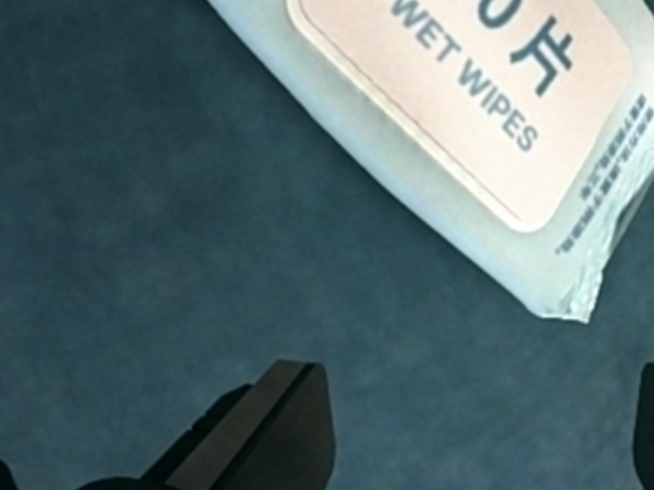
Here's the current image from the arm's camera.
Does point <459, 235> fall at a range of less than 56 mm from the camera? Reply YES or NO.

NO.

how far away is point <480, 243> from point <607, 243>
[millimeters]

66 mm.

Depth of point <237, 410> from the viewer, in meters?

0.066 m.

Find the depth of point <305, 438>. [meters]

0.073 m.

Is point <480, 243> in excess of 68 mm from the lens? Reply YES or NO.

YES.

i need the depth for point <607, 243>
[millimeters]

166 mm.

